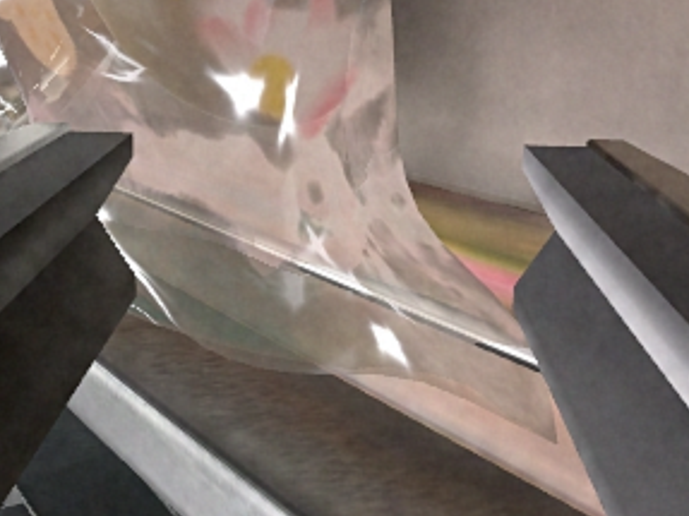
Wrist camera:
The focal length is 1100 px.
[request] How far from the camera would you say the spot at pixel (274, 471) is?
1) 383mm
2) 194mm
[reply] 2) 194mm
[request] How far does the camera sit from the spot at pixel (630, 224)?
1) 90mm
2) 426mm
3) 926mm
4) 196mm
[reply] 1) 90mm
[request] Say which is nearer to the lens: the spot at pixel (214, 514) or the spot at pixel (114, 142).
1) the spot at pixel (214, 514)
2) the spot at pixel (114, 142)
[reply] 2) the spot at pixel (114, 142)
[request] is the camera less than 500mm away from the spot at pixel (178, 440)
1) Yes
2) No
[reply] 1) Yes
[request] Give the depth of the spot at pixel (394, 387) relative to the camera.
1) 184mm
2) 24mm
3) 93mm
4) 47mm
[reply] 1) 184mm
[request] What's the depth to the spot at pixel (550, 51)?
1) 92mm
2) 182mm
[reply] 2) 182mm
